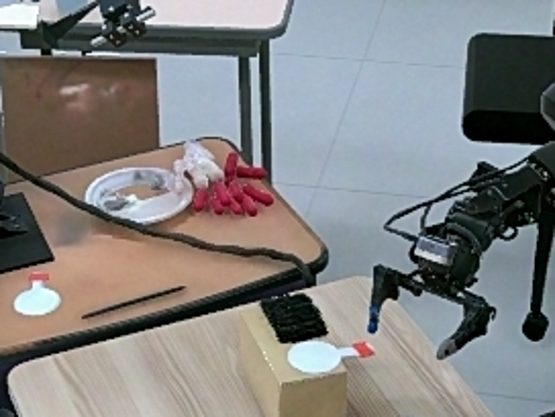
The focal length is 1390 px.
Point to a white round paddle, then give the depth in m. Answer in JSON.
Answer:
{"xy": [315, 352], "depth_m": 1.863}

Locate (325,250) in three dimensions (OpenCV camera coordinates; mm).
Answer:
(78, 68, 2246)

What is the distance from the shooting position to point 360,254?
3550mm

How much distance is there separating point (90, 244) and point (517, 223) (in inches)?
29.80

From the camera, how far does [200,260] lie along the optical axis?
222.7cm

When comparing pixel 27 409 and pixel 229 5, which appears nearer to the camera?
pixel 27 409

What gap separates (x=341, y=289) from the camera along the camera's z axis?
2.164 m

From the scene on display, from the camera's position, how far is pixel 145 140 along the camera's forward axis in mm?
2933

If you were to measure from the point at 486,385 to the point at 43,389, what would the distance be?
4.575 ft

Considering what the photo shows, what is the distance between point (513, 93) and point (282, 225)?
1.059 m

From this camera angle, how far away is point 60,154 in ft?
9.751

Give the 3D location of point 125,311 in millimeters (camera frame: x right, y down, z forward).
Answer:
(-233, 158, 2113)

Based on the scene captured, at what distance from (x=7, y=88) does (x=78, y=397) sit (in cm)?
114.2

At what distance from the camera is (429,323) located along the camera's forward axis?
3.296m

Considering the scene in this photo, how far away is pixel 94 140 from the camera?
294.8cm

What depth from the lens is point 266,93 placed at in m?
3.397
